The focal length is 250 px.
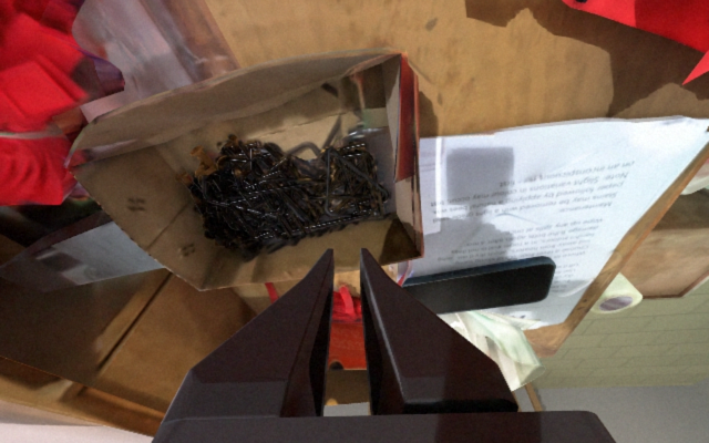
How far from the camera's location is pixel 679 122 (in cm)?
17.1

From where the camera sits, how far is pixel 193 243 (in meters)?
0.219

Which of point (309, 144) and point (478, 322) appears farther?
point (478, 322)

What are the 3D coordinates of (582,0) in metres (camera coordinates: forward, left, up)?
(0.119, -0.110, 0.107)

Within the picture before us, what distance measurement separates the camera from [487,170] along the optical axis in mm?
200

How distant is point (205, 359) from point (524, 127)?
8.77 inches

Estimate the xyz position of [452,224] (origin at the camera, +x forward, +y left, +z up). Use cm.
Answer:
(23.8, -9.5, -0.3)

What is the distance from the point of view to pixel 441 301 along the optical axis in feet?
1.014

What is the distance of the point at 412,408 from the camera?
0.133ft

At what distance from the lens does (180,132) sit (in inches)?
7.24

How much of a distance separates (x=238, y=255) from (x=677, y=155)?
373mm

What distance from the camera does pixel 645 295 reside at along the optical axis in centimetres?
84.6

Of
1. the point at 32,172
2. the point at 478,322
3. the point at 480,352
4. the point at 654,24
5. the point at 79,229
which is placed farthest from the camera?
the point at 478,322

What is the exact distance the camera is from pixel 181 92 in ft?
0.361

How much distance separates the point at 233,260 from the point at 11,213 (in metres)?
0.217

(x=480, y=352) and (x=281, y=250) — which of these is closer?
(x=480, y=352)

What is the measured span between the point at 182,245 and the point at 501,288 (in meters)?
0.332

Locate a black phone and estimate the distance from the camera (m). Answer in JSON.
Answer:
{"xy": [439, 287], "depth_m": 0.289}
